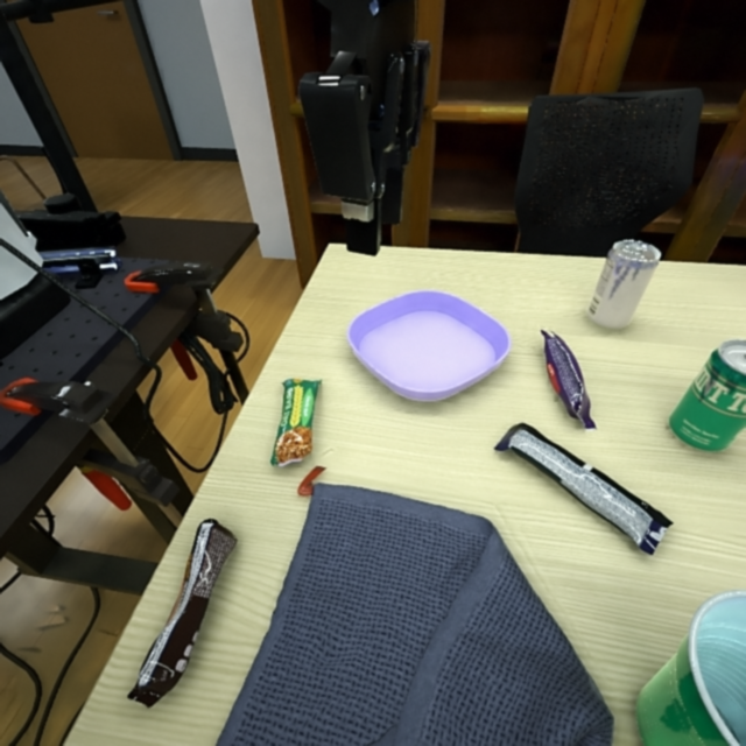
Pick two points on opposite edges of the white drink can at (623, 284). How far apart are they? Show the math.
Real span: about 5.8 cm
Opposite edges: (600, 274), (643, 294)
Span in pixels = sqrt((643 - 600)^2 + (294 - 274)^2) = 47 px
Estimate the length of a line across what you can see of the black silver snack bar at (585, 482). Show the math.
Real span: about 3.4 cm
Opposite edges: (575, 498), (595, 468)
Span in pixels = sqrt((595 - 575)^2 + (498 - 468)^2) = 36 px
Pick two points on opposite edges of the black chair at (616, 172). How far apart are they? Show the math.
Real span: about 44.6 cm
Opposite edges: (518, 172), (693, 172)
Span in pixels = 693 - 518 = 175 px
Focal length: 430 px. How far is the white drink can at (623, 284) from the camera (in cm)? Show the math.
Depth = focal length * real span / span in pixels = 430 * 5.8 / 47 = 53.1 cm
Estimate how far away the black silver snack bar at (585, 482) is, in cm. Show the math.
Depth = focal length * real span / span in pixels = 430 * 3.4 / 36 = 40.6 cm
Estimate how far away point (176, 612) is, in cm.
31.5
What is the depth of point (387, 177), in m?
0.286
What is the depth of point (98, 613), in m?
0.992
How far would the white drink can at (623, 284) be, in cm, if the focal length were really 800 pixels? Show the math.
Depth = focal length * real span / span in pixels = 800 * 5.8 / 47 = 98.7 cm
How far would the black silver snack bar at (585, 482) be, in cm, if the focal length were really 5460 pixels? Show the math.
Depth = focal length * real span / span in pixels = 5460 * 3.4 / 36 = 515.7 cm
